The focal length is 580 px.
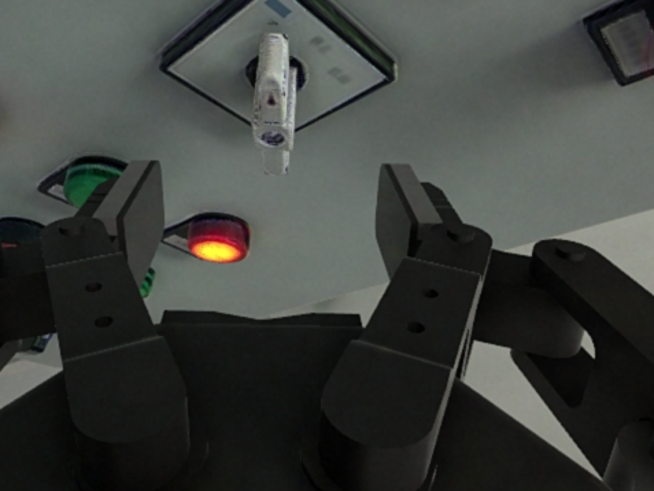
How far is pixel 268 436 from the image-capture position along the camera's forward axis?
0.070 metres

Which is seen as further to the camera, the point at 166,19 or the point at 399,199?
the point at 166,19

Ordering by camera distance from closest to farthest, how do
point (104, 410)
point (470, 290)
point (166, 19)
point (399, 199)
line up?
point (104, 410) → point (470, 290) → point (399, 199) → point (166, 19)

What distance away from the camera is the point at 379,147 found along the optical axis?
0.217 m

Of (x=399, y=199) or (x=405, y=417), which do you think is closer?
(x=405, y=417)

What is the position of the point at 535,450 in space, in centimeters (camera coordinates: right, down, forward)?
(2.3, 2.3, 7.2)

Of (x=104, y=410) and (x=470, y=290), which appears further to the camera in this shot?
(x=470, y=290)

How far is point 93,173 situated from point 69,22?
70 millimetres

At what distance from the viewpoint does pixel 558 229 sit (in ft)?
0.898

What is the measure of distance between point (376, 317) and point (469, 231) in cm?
4.0

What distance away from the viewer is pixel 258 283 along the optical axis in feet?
1.123

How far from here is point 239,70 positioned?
0.170 metres

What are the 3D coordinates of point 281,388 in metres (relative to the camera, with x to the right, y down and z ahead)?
(-0.006, 0.018, 0.077)

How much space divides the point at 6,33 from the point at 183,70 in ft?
0.181

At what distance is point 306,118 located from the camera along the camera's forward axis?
0.191 meters

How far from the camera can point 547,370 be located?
11.3cm

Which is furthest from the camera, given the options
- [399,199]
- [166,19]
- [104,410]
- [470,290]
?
[166,19]

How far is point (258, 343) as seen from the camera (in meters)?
0.085

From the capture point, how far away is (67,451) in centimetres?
6.6

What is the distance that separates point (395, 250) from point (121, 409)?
86 millimetres

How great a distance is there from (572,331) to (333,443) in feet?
0.221

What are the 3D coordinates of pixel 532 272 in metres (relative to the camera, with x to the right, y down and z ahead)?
(0.037, 0.004, 0.112)

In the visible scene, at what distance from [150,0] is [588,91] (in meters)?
0.137
